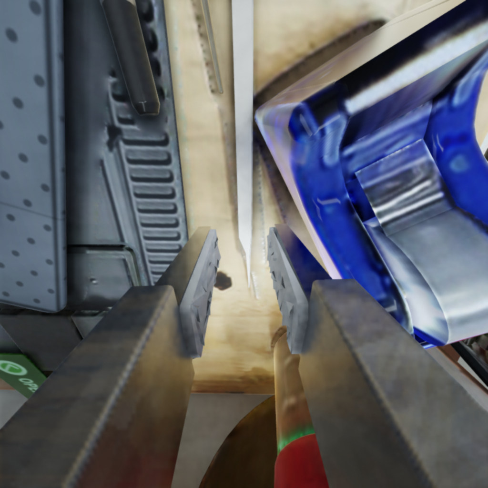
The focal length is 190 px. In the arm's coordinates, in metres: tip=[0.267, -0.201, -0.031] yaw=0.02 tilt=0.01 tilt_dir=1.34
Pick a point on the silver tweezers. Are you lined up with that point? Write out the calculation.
Silver tweezers: pixel (245, 218)
Where the gripper would land: (242, 230)
Offset right in the picture ≈ 0.001 m
Offset up in the picture ≈ 0.006 m
Picture right, in the arm's axes = (cos(yaw), sin(yaw)) = (cos(0.02), sin(0.02)) = (1.000, 0.020)
Picture up, in the arm's axes = (-sin(yaw), cos(yaw)) = (-0.020, 1.000)
Move = offset right · picture right + offset up · picture up = 0.001 · (1.000, 0.020) + 0.006 · (-0.020, 1.000) = (0.001, 0.006) m
Target = tip + move = (0.267, -0.201) + (0.001, 0.006) = (0.268, -0.195) m
Length of the move = √(0.001² + 0.006²) = 0.006 m
Lined up (within 0.02 m)? 0.006 < 0.02, so yes
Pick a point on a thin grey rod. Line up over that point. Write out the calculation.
Thin grey rod: pixel (206, 10)
Where the gripper would land: (242, 230)
Offset right in the picture ≈ -0.008 m
Offset up in the picture ≈ 0.069 m
Picture right, in the arm's axes = (cos(yaw), sin(yaw)) = (cos(0.02), sin(0.02)) = (1.000, 0.020)
Picture up, in the arm's axes = (-sin(yaw), cos(yaw)) = (-0.020, 1.000)
Move = offset right · picture right + offset up · picture up = -0.008 · (1.000, 0.020) + 0.069 · (-0.020, 1.000) = (-0.009, 0.069) m
Target = tip + move = (0.267, -0.201) + (-0.009, 0.069) = (0.258, -0.132) m
Length of the move = √((-0.009)² + 0.069²) = 0.070 m
Lined up already (within 0.02 m)? 0.070 ≥ 0.02, so no
